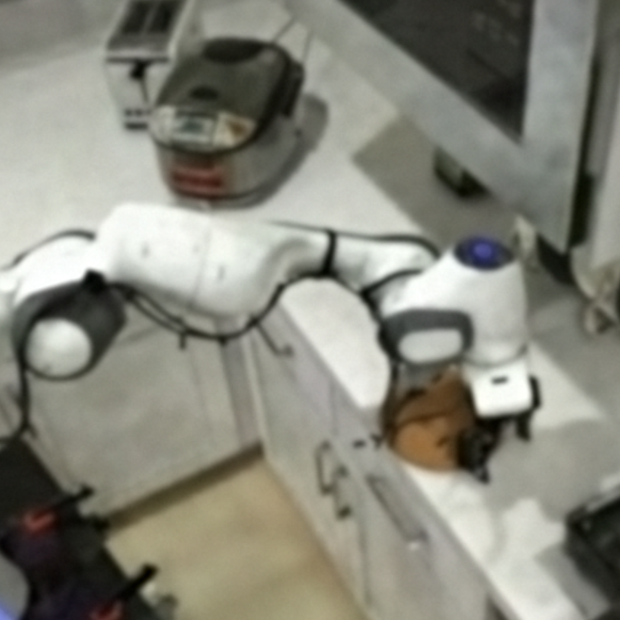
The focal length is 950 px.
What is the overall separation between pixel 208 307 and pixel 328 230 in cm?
19.9

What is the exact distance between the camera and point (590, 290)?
1390 millimetres

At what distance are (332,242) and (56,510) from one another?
70.1 centimetres

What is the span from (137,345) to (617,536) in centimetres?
114.4

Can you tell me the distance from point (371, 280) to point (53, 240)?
37.3cm

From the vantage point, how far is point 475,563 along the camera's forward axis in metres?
1.210

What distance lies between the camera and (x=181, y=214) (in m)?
1.018

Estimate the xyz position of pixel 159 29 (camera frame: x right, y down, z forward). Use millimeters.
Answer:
(-309, -574, 1961)

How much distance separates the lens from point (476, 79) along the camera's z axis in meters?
0.858

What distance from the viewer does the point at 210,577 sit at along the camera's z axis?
2273 mm

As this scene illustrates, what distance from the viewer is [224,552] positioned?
2.317 m

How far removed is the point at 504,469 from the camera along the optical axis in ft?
4.253

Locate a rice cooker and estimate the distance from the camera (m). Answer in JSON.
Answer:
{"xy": [219, 137], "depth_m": 1.636}

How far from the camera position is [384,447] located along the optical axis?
4.477ft

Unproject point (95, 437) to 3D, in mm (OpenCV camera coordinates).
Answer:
(-477, 285, 2116)

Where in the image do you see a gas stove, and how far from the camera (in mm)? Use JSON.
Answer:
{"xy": [595, 510], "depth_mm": 1185}
